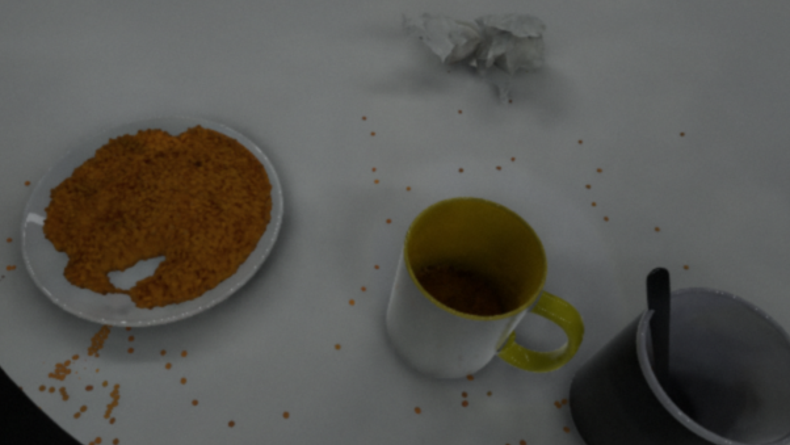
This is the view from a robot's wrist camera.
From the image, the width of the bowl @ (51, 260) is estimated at 7.4 inches.
